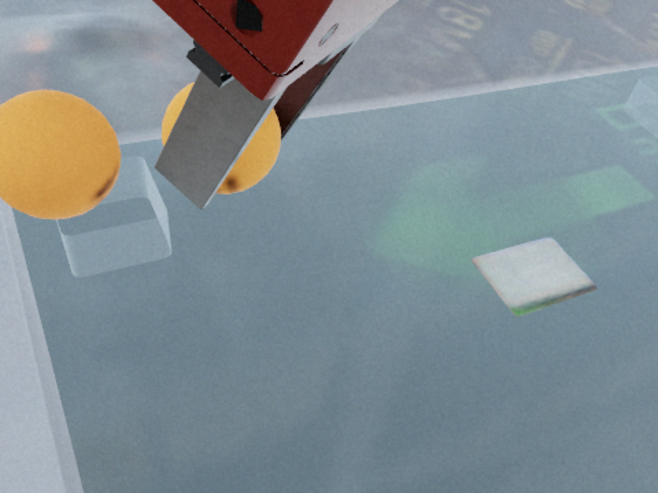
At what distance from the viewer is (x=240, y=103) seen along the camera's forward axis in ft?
0.578

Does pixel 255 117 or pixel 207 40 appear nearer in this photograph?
pixel 207 40

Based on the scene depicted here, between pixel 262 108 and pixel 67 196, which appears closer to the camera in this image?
pixel 262 108

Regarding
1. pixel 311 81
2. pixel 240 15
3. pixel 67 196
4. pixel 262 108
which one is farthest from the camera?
pixel 311 81

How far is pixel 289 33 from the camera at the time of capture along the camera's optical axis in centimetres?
8.9

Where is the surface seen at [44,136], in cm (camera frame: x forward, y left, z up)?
(19.2, 8.1, 3.2)

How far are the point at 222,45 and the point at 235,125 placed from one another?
0.287ft

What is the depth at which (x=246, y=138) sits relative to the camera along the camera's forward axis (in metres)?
0.184

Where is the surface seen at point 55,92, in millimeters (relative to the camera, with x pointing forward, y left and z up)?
(203, 83, 47)

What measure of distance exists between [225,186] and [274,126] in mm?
26

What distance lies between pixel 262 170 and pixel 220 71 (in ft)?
0.399

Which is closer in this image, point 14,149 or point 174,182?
point 14,149

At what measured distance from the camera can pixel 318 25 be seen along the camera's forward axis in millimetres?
87

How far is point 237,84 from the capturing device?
0.172 metres

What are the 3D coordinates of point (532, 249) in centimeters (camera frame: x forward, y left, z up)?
(23.3, -7.4, -0.1)

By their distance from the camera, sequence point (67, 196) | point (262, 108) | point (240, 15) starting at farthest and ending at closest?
point (67, 196)
point (262, 108)
point (240, 15)

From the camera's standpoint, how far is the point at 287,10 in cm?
8.7

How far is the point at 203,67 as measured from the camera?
0.102m

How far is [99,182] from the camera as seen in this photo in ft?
0.669

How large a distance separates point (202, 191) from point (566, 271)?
12.8 centimetres

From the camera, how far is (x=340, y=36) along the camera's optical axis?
0.107 metres
